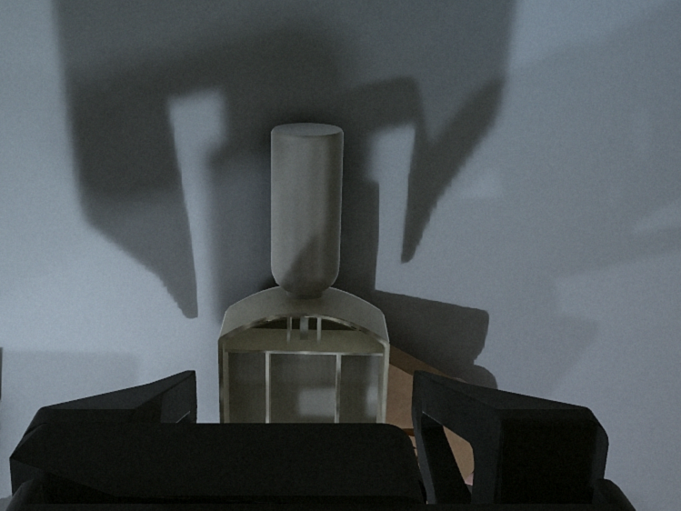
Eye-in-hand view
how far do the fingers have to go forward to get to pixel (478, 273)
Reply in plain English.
Counting only the direction the gripper points, pixel (478, 273) is ahead of the jaw tips by 40 millimeters.

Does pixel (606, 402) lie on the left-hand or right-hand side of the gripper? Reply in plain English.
In this image, pixel (606, 402) sits on the gripper's right.

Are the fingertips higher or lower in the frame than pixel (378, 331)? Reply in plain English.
The fingertips are lower in the frame.

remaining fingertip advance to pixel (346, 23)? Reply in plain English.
Looking down the gripper's axis, the fingertips are behind pixel (346, 23) by 11 millimeters.

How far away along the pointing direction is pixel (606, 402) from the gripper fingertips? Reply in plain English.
For the fingertips to be even with pixel (606, 402), the arm must advance 68 millimeters.

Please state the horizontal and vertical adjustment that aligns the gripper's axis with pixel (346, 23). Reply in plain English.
Getting the TCP in line with pixel (346, 23) takes 10 millimeters to the right and 100 millimeters up.

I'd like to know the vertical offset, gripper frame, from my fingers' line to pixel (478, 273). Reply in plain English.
To bring the jaws onto pixel (478, 273) vertically in the wrist view, the gripper should travel 21 millimeters up.

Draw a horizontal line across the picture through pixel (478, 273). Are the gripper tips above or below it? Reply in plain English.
The gripper tips appear below pixel (478, 273) in the picture.

